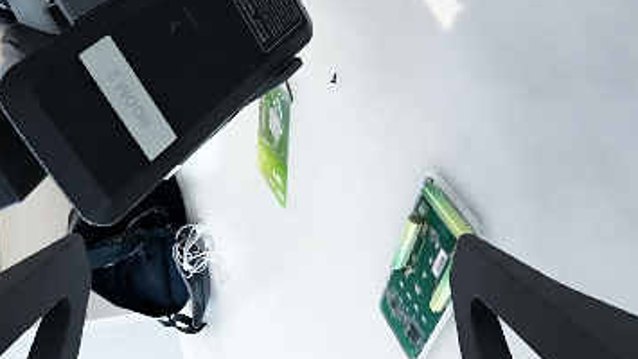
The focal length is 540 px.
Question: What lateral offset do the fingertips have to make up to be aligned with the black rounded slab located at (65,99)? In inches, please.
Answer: 2.4 left

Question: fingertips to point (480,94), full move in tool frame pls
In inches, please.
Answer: 3.9 right; 0.5 down; 4.9 forward

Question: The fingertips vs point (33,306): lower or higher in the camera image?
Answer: Higher.

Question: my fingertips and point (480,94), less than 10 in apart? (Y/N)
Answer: Y.

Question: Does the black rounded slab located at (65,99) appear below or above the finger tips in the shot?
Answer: Above.

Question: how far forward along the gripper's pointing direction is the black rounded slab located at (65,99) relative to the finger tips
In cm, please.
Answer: 4.8

